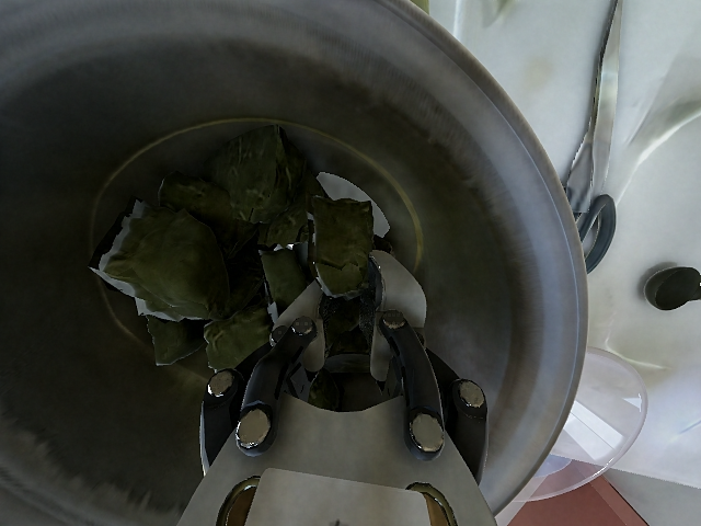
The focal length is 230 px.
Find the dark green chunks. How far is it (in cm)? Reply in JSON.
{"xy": [353, 237], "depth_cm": 10.1}
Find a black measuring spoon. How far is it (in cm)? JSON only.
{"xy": [679, 288], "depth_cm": 20.8}
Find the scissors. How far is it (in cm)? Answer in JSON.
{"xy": [601, 121], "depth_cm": 16.1}
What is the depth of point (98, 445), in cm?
11.8
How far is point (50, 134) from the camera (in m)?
0.077
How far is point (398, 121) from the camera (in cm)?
6.7
